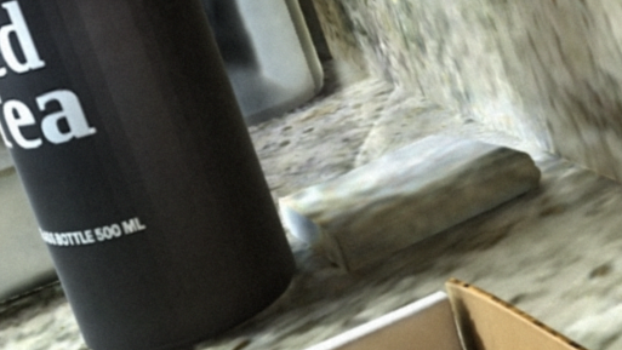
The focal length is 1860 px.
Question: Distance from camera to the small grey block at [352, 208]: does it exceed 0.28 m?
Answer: yes

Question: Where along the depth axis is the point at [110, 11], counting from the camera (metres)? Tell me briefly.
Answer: The camera is 0.529 m from the point at [110, 11].

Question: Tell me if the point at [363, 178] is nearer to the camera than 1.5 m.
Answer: yes

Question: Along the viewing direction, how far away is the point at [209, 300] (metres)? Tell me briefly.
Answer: 0.552 m or so.

